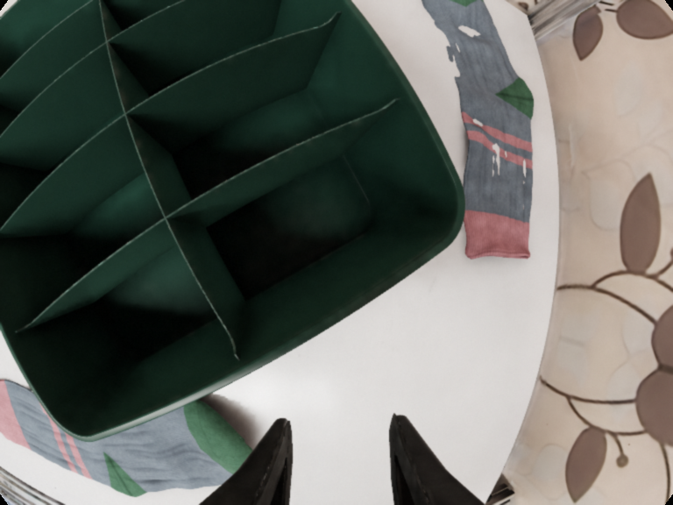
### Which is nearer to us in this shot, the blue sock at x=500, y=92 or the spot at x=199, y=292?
the spot at x=199, y=292

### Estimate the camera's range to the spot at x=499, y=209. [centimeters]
21.7 cm

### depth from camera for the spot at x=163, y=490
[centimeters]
15.7 cm

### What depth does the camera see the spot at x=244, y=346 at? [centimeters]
11.2 cm

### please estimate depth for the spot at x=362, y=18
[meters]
0.102 m

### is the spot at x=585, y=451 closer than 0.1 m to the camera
no

